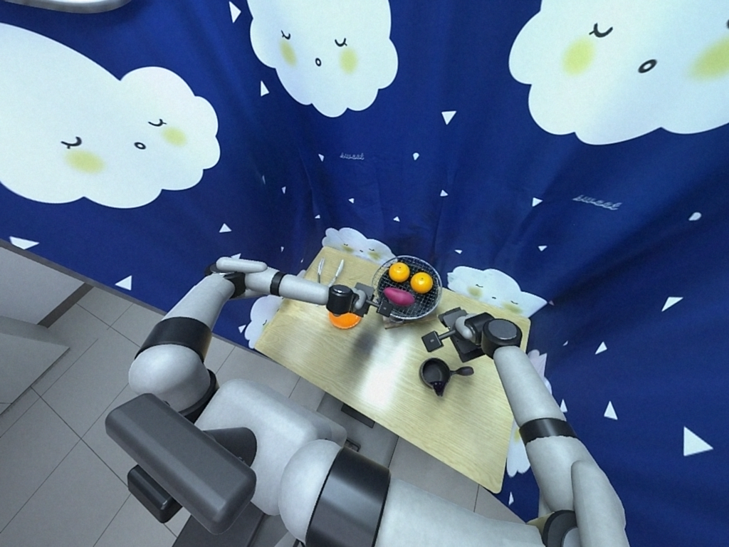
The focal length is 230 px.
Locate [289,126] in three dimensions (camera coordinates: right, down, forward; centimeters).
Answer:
(-23.1, -45.3, 71.7)

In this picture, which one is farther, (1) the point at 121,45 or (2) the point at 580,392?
(2) the point at 580,392

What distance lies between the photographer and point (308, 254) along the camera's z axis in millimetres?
1133

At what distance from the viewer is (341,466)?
0.243m

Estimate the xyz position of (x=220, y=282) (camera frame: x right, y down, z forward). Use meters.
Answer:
(-0.320, 0.020, 0.517)

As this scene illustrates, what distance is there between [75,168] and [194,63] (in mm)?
288

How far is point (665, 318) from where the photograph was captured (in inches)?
15.96

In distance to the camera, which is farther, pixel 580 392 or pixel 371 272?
pixel 371 272

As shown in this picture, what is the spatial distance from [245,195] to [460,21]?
588 millimetres

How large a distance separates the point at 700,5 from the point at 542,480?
602 millimetres

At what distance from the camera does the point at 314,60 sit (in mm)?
520

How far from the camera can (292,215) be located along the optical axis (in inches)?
35.02

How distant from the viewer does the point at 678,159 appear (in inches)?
15.76

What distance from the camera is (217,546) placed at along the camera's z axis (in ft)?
1.127

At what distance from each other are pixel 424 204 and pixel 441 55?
37.3 centimetres

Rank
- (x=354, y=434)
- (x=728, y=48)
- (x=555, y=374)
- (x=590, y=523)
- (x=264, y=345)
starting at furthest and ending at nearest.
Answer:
(x=354, y=434) > (x=264, y=345) > (x=555, y=374) > (x=728, y=48) > (x=590, y=523)

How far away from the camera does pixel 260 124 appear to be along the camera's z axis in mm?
639
